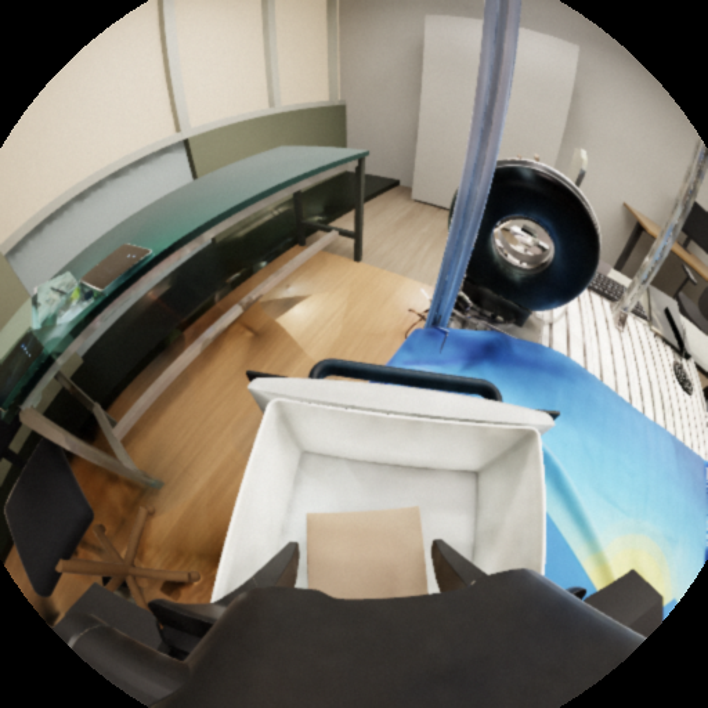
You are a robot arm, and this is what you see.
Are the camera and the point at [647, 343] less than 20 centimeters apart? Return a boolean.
False
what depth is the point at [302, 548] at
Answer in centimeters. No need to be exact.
16 centimeters.
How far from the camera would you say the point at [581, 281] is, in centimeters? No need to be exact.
30 centimeters.
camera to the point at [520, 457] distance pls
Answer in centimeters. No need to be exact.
13 centimeters.
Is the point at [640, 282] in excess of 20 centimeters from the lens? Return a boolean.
True
